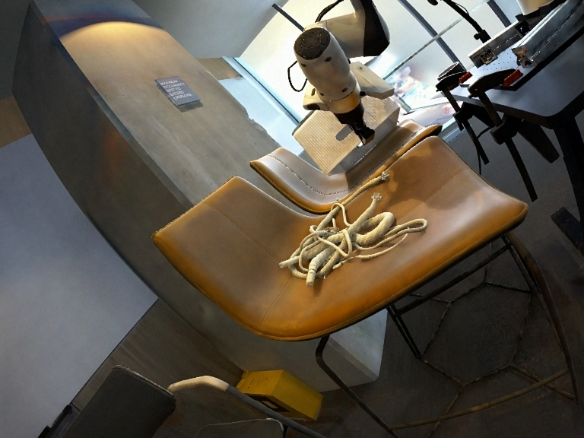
1. In terms of depth, which comes first from the camera: the braided white rope located at (375, 199) or the point at (510, 107)? Return JSON.
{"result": "point at (510, 107)"}
2. How far is the point at (279, 217) from me, looking through this camera? (Unit: millimetres) Return JSON.
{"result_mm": 684}
3. Could you estimate how far the dark grey armchair located at (115, 407) is from the camera? (Unit: millimetres) Return JSON.
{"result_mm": 621}
4. How much distance separates the camera from the white cord located at (398, 234)? (Unit: millimetres) Return JSON.
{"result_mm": 370}
5. which is nearer, the point at (296, 250) or the point at (528, 54)
Return JSON.
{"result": "point at (528, 54)"}
6. Guess how far the brown chair located at (211, 246) is from the lens. (Unit: millimetres) Return JSON.
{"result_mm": 486}
7. Which lies at the greater depth: the point at (182, 234) or the point at (111, 379)? Return JSON.
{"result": "point at (111, 379)"}
8. farther from camera: the thick white rope located at (379, 219) or the point at (309, 169)? Return JSON.
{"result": "point at (309, 169)"}
